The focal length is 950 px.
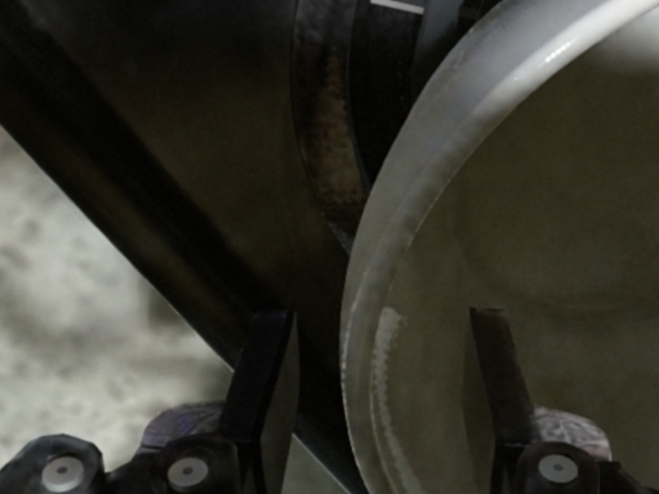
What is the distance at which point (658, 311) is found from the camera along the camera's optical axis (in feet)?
0.830

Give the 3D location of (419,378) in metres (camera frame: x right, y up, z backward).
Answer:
(0.020, -0.030, -0.212)

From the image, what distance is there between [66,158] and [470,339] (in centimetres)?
11.4

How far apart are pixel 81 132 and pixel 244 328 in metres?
0.068

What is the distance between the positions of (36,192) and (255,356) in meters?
0.158

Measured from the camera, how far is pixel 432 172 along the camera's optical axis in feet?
0.459

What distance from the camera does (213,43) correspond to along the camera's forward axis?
0.228 m

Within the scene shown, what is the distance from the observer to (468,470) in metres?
0.213

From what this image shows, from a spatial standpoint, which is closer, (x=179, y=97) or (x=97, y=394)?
(x=179, y=97)

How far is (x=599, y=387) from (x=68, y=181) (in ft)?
0.475

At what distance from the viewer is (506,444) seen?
139 mm

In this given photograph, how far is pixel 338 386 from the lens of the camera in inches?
11.14

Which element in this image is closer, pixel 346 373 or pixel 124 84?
pixel 346 373

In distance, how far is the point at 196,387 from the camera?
1.097 ft

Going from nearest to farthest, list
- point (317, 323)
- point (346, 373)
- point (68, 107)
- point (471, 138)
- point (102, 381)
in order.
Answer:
point (471, 138) < point (346, 373) < point (68, 107) < point (317, 323) < point (102, 381)

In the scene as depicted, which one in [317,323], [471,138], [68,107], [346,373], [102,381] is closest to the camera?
[471,138]

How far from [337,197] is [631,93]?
0.255 feet

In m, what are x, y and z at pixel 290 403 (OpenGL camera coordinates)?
(-0.007, -0.028, -0.166)

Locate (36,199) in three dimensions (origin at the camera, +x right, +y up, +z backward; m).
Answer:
(-0.088, 0.014, -0.292)

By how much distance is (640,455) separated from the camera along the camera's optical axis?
234mm

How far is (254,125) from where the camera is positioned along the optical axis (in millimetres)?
239

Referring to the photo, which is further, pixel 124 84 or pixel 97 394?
pixel 97 394

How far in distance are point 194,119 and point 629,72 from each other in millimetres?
105
